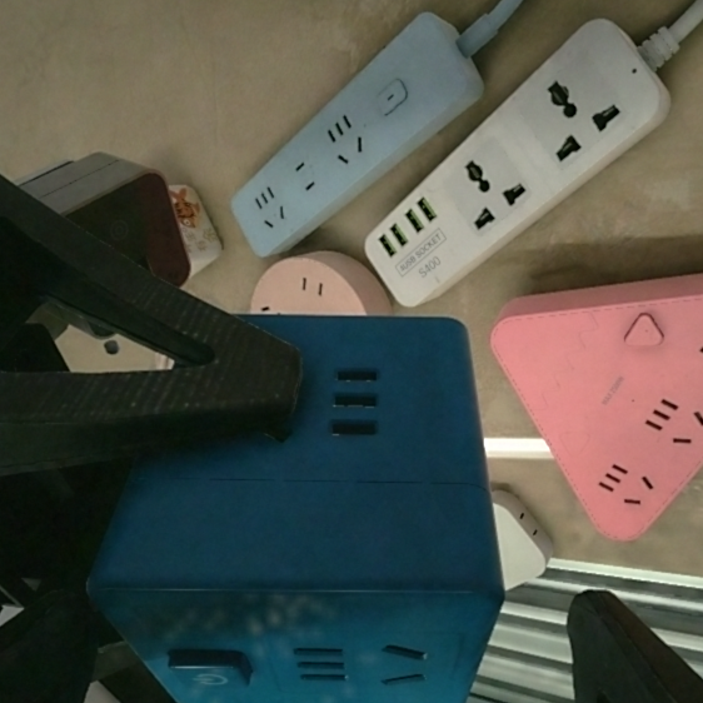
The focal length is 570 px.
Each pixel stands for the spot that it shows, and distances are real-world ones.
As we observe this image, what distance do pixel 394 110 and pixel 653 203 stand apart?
0.448ft

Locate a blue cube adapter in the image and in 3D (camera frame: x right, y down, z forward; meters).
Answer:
(242, 589), at (-0.015, 0.033, 0.077)

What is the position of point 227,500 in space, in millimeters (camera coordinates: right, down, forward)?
(-19, 23, 86)

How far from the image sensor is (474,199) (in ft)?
0.93

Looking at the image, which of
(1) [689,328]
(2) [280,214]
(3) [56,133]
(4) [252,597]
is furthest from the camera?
(3) [56,133]

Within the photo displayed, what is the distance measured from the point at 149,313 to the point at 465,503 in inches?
2.51

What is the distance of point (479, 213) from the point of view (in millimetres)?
283

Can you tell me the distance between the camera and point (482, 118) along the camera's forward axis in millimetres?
301

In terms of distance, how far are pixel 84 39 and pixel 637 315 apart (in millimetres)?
454

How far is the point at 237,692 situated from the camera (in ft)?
0.35

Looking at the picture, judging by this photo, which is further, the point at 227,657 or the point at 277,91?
the point at 277,91

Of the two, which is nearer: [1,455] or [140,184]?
[1,455]

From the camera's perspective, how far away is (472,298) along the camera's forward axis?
0.33 m

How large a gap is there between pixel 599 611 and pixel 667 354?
194 mm

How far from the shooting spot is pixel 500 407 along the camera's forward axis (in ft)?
1.11

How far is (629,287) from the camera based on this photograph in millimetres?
260

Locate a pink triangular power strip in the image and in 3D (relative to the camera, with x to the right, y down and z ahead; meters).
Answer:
(637, 397), at (0.133, 0.021, 0.256)

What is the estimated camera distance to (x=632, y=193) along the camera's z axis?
0.27 m

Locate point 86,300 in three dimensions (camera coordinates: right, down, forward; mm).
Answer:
(-50, -9, 112)
